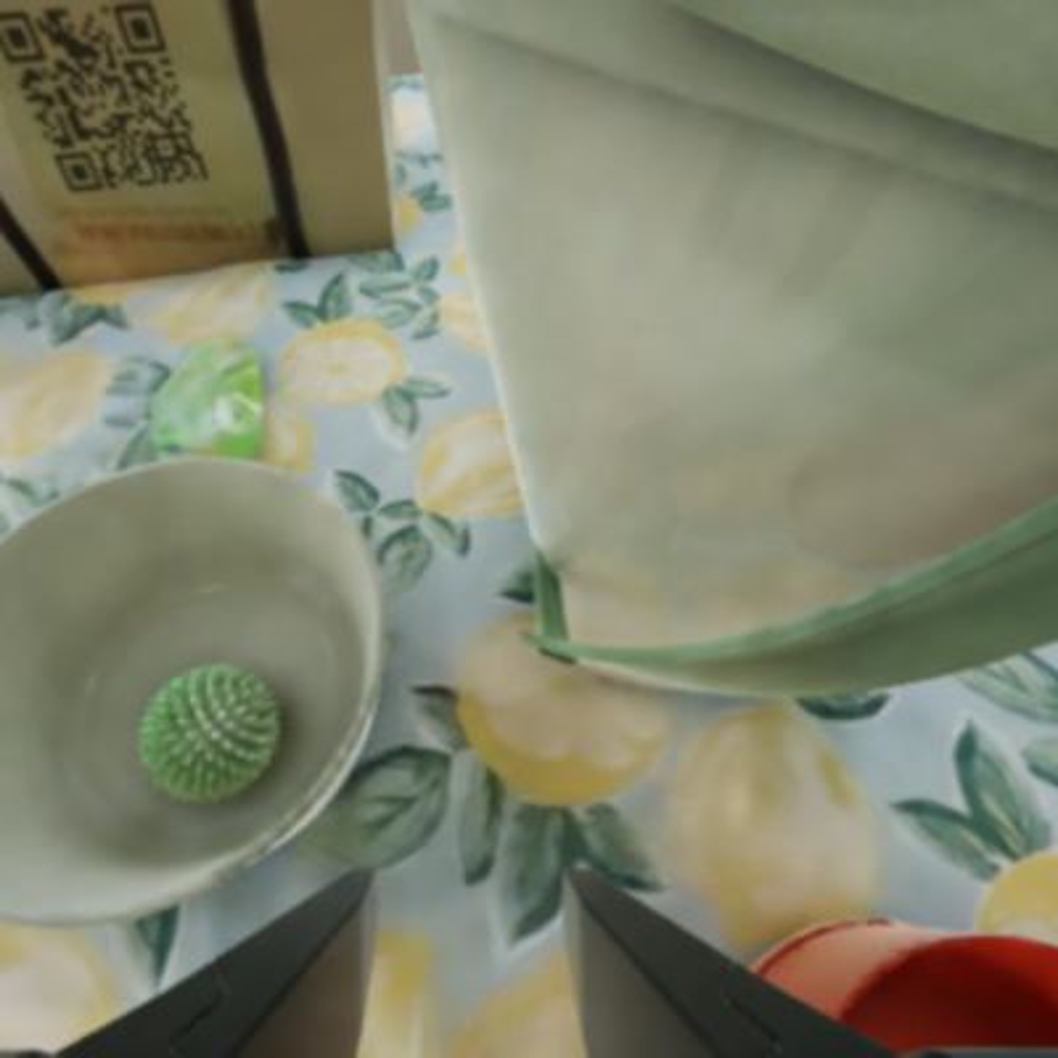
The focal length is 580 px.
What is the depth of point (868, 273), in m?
0.071
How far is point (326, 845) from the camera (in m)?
0.204
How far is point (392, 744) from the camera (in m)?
0.221
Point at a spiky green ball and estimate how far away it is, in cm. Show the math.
Pixel: (228, 710)
Endpoints: (173, 680), (245, 787)
Size in pixels = √((245 − 173)² + (787 − 680)²) = 129 px
Real size ≈ 4.5 cm
Depth = focal length × real size ÷ size in pixels = 580 × 4.5 ÷ 129 = 20.2 cm
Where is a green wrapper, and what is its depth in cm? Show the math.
Pixel: (218, 374)
Endpoints: (150, 401), (261, 398)
Size in pixels = √((261 − 150)² + (401 − 398)²) = 111 px
Real size ≈ 6.1 cm
Depth = focal length × real size ÷ size in pixels = 580 × 6.1 ÷ 111 = 31.9 cm
